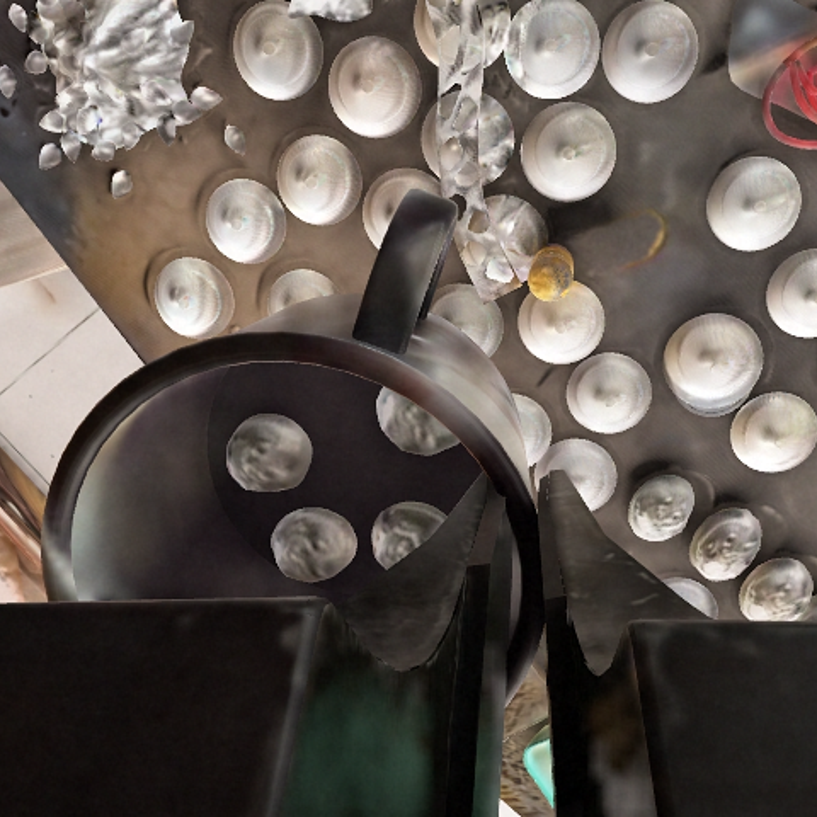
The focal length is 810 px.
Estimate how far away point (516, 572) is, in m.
0.151
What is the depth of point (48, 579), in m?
0.129
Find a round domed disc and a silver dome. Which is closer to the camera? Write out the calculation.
Round domed disc: pixel (363, 79), depth ≈ 24.4 cm
Silver dome: pixel (773, 586), depth ≈ 28.3 cm
Comparison: 24.4 < 28.3
Answer: round domed disc
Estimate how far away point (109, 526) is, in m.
0.144
